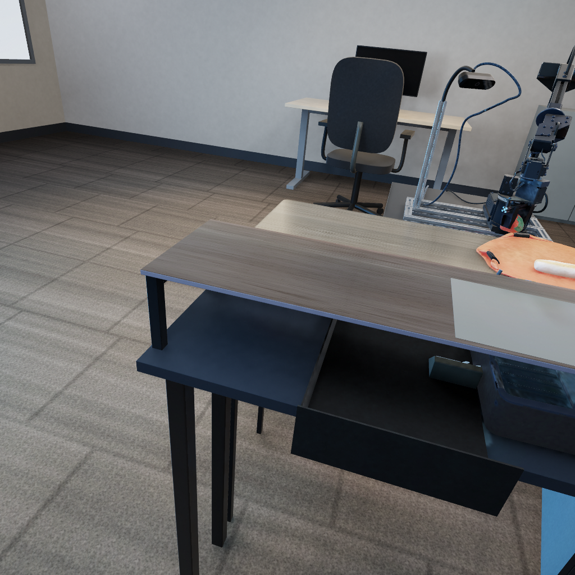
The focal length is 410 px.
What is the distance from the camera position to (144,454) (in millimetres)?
1257

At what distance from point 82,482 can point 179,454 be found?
709 mm

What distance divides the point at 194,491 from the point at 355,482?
0.67 metres

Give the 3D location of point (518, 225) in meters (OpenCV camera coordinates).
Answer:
(0.485, -0.130, 0.866)

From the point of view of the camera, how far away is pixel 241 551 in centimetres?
104.0

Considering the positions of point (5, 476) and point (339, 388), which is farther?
point (5, 476)

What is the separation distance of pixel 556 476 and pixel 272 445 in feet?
3.26

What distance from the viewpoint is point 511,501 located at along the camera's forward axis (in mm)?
1231

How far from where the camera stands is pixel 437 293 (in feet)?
1.71

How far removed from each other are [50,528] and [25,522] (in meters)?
0.07

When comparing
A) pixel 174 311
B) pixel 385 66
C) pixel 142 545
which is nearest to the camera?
pixel 142 545

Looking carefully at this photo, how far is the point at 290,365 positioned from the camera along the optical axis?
564 millimetres

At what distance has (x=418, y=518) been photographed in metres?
1.16

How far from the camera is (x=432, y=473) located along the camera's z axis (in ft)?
1.30

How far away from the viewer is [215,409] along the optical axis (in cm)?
81.0

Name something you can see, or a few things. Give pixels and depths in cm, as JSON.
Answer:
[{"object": "elongated cream-colored food", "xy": [570, 270], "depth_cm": 81.0}]

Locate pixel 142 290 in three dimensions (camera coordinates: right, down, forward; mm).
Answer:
(-729, 15, 2067)

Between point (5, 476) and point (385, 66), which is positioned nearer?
point (5, 476)
